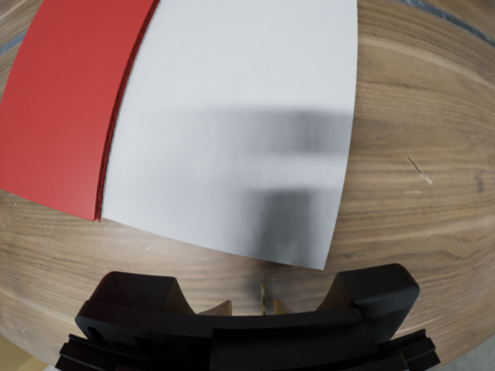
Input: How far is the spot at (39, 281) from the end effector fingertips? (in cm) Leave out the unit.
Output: 23.9
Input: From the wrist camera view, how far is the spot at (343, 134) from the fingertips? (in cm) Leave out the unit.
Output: 12.6
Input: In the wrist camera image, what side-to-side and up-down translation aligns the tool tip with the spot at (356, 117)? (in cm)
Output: 8.3 right, 11.9 up
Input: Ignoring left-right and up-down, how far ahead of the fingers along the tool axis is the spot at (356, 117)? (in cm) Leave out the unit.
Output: 6.8
